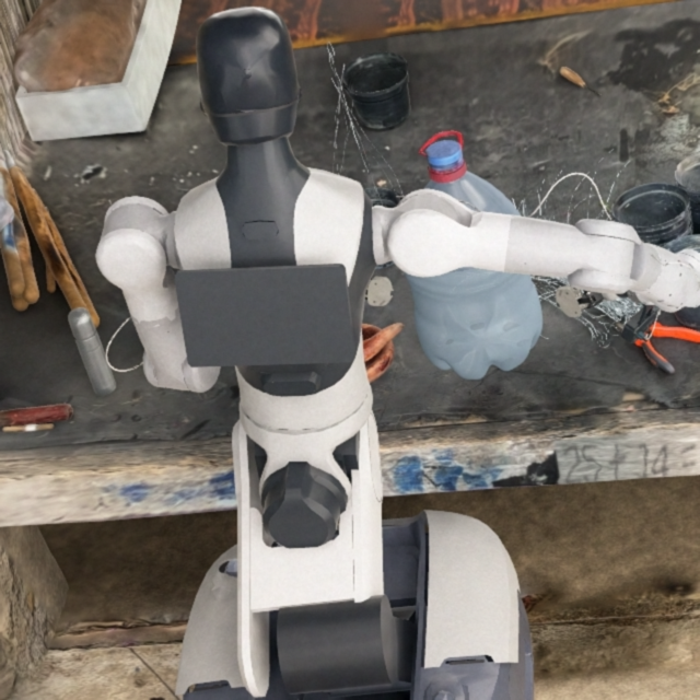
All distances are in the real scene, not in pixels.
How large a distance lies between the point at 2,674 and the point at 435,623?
3.428ft

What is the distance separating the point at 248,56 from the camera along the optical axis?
3660 mm

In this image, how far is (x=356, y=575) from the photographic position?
158.92 inches

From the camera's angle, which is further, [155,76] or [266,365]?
[155,76]

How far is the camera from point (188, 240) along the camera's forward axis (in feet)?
12.60

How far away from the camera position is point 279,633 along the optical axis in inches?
157.32

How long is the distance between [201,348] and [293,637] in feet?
1.71

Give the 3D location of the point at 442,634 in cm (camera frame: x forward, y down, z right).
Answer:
(414.6, 49.1, 15.9)

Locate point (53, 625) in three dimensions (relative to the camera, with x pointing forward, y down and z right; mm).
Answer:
(4931, 564, -609)

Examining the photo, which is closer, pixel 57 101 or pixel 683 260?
pixel 683 260

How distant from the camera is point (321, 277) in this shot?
3750mm

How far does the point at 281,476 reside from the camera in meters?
4.07

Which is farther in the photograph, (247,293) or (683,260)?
(683,260)

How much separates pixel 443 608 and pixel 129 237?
87.3cm

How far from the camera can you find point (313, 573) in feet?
13.31

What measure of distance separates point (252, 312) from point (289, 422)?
0.31 meters

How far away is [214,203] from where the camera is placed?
149.85 inches
